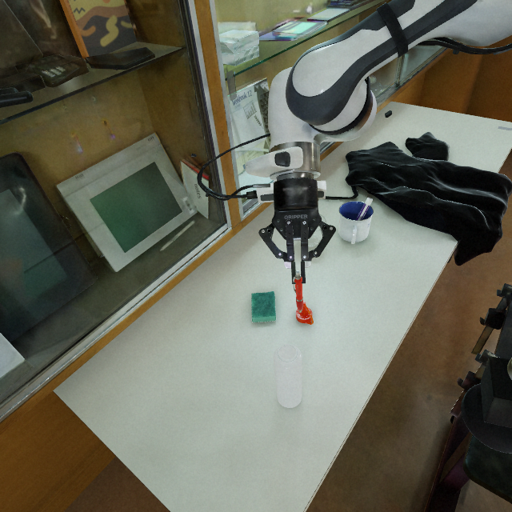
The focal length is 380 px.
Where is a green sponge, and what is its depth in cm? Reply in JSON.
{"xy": [266, 302], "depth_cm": 95.5}
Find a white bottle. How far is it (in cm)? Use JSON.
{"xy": [282, 370], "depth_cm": 67.1}
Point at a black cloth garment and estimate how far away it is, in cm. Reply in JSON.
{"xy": [460, 212], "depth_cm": 109.3}
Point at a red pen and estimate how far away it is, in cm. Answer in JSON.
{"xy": [298, 282], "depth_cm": 63.1}
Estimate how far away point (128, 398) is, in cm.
81.6
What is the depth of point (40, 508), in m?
1.269
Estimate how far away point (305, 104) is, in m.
0.509
